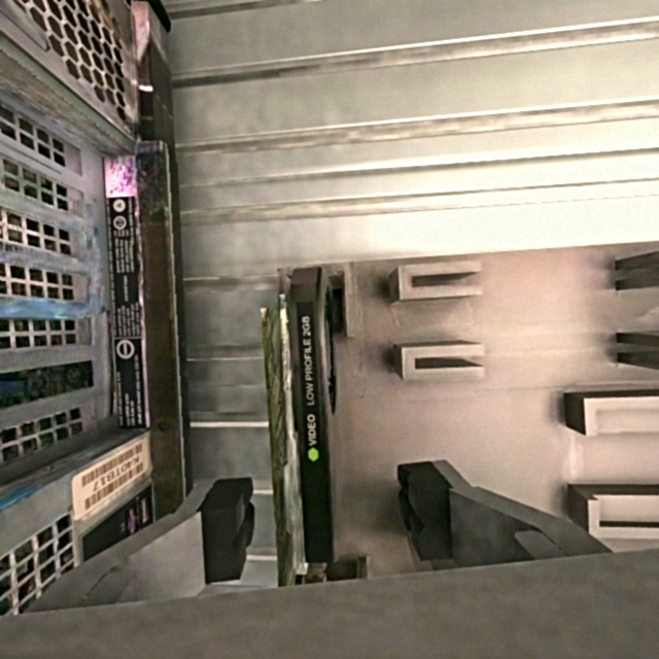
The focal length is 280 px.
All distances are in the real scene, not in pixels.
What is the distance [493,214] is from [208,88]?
177 mm

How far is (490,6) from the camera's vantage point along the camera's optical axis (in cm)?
14.8

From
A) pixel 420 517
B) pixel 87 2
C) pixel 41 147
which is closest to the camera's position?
pixel 420 517

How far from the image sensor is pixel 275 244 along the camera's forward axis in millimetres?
159

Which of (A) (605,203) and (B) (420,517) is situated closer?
(B) (420,517)

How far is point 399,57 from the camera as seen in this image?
0.16 m

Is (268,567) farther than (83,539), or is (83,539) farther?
(268,567)

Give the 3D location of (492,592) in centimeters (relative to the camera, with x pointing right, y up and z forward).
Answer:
(2.0, -3.2, 3.3)

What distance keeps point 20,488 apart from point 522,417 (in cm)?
21.1

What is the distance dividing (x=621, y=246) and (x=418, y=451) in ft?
0.47

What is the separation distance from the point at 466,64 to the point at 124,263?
0.21 meters

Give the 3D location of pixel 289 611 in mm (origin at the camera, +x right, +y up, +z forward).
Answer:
(-5, -33, 33)

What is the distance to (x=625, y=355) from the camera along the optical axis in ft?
0.44

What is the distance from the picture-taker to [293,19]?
15.6 cm

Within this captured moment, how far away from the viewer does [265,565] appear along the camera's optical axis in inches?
6.43

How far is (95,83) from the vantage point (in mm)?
120

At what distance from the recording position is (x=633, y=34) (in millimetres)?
152
